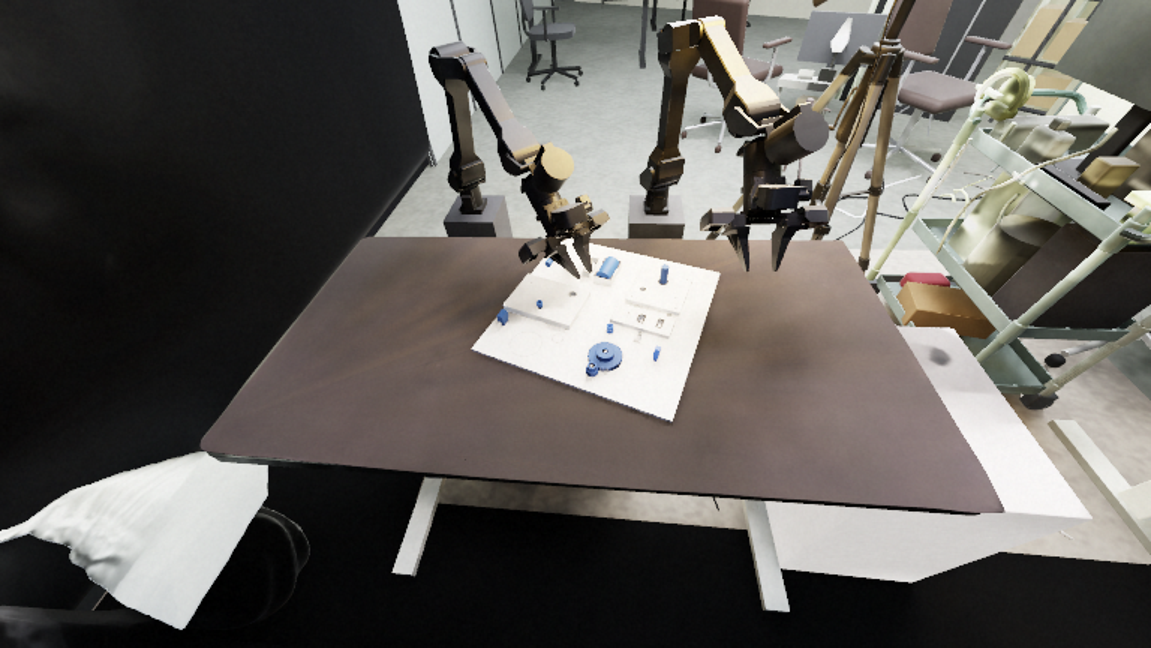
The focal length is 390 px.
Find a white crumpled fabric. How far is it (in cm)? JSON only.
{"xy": [182, 530], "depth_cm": 85.8}
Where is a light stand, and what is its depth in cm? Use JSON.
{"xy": [886, 89], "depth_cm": 83.8}
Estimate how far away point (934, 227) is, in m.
1.562
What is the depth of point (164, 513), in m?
0.880
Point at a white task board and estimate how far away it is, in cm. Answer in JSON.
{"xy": [570, 338], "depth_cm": 73.9}
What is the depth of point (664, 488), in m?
0.550
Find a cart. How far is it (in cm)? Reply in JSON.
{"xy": [1009, 357], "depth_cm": 147.0}
